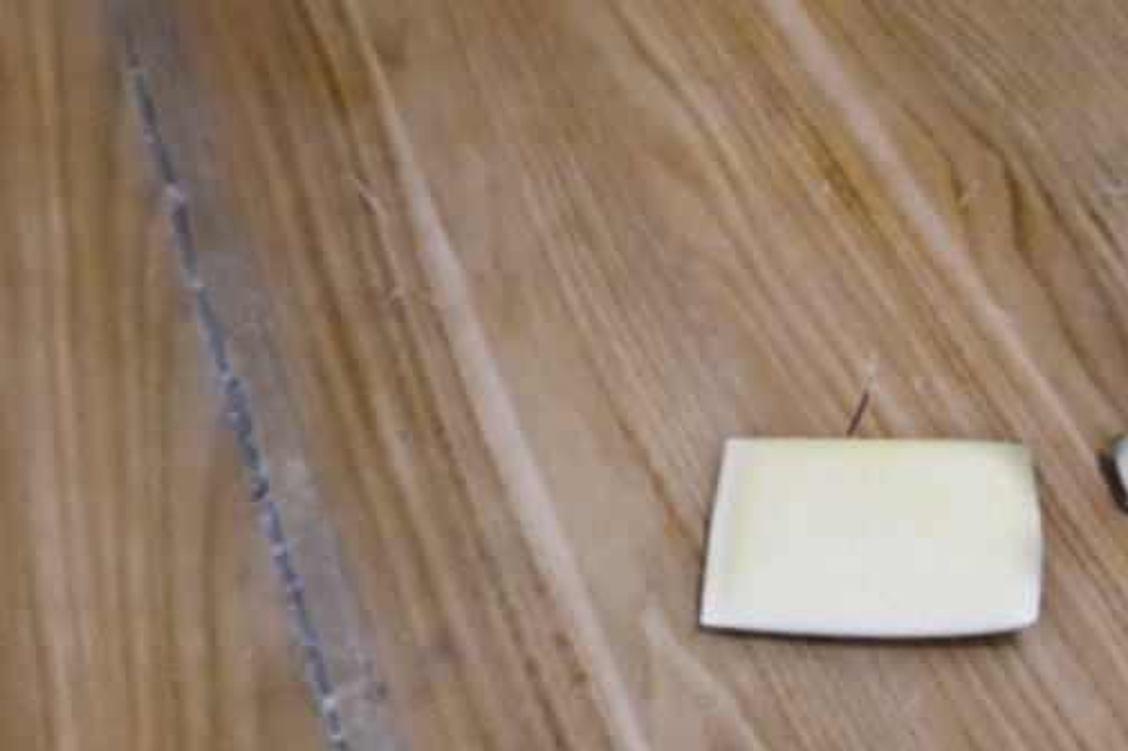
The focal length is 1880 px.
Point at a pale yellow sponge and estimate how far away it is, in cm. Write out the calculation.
Position in the image: (893, 568)
Opposite edges: (708, 538), (1039, 538)
Apparent size = 1039 - 708 = 331 px
True size ≈ 10.5 cm
Distance from the camera = focal length * true size / apparent size = 1880 * 10.5 / 331 = 59.6 cm
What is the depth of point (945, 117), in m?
0.736
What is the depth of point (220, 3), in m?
0.850
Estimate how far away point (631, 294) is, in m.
0.701
